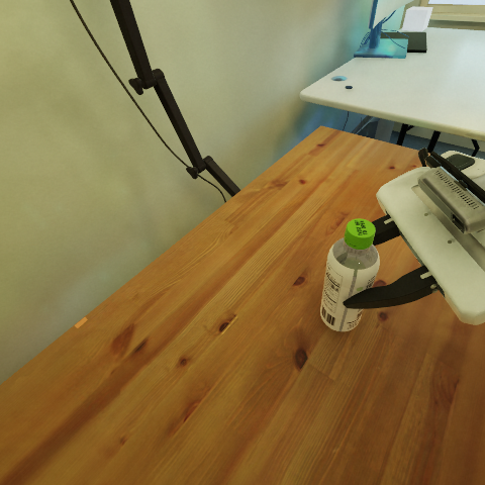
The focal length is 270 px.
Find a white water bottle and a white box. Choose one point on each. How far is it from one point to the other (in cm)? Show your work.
White water bottle: pixel (345, 271), depth ≈ 29.9 cm
White box: pixel (423, 14), depth ≈ 151.2 cm
Difference in the image plane ≈ 153.5 cm
Depth difference = 151.2 − 29.9 = 121.3 cm
Total distance = √(difference in the image plane² + depth difference²) = √(153.5² + 121.3²) = 195.6 cm
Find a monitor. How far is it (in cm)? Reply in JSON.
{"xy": [376, 44], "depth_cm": 134.0}
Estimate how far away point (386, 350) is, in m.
0.408
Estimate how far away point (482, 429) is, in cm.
33.7
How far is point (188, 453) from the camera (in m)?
0.339
